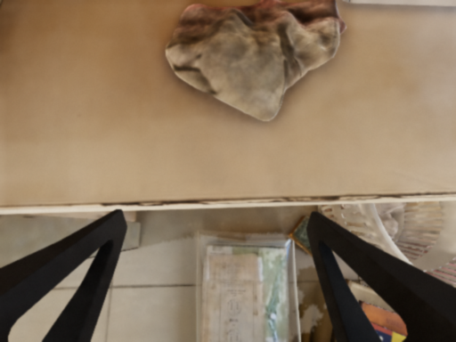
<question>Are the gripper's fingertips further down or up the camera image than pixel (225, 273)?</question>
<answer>Up.</answer>
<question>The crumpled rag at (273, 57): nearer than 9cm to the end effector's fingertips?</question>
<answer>Nope.</answer>
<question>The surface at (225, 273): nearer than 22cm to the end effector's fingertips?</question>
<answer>Nope.</answer>
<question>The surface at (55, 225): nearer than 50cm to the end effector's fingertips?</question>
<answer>Yep.</answer>
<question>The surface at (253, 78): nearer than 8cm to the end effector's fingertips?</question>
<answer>Nope.</answer>
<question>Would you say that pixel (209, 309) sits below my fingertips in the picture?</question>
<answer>Yep.</answer>
